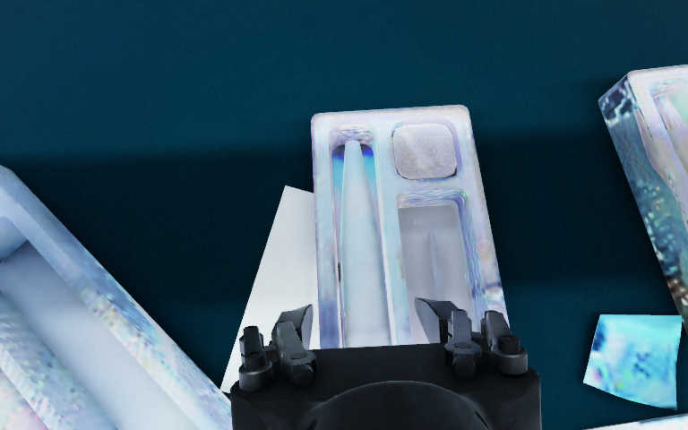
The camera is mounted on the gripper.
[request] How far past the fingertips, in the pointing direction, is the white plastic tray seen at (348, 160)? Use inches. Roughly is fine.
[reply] 1 inch
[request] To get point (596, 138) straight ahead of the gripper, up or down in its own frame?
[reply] Up
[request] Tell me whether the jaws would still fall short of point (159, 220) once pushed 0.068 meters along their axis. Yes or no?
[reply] No
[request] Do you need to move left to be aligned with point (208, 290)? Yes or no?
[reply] Yes
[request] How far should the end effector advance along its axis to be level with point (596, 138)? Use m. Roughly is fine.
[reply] 0.06 meters
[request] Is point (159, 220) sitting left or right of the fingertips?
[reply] Left
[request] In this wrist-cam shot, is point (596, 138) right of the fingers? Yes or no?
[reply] Yes
